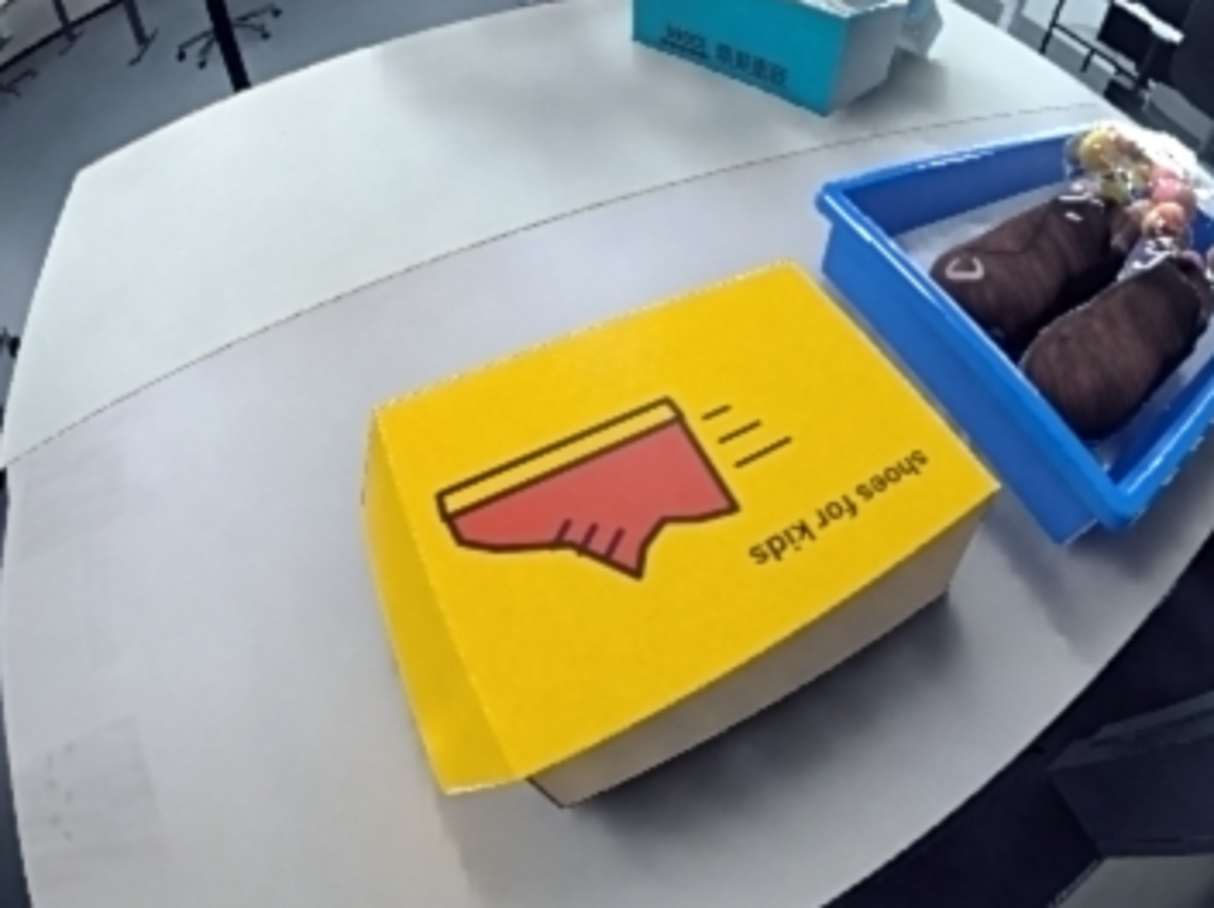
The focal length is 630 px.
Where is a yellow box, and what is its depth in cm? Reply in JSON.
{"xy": [789, 521], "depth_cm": 20.6}
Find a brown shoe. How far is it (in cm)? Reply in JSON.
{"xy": [1078, 380], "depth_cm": 27.5}
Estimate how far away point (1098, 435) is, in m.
0.283
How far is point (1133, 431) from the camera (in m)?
0.305
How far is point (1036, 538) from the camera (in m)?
0.292
